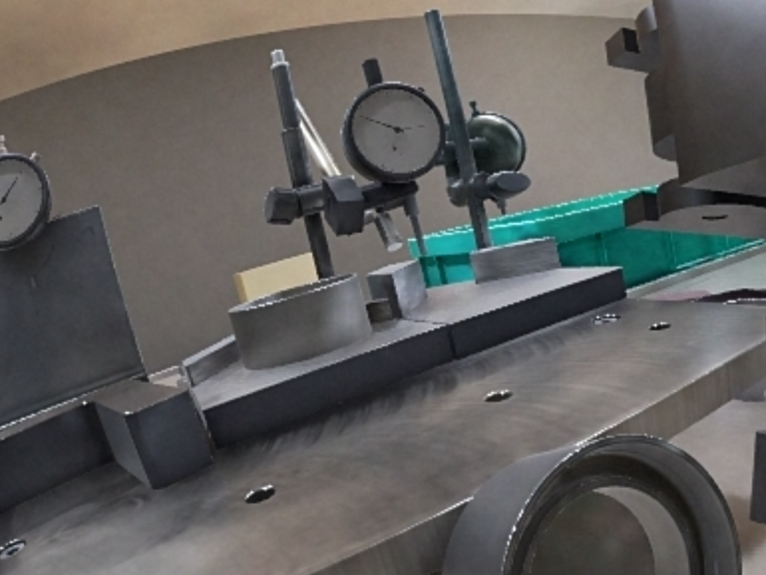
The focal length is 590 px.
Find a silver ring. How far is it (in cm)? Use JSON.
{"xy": [265, 329], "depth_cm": 26.5}
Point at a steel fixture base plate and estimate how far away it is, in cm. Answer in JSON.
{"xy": [293, 548], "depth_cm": 13.8}
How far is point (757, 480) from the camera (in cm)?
13.3
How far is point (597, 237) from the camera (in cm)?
73.4
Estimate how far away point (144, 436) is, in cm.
19.2
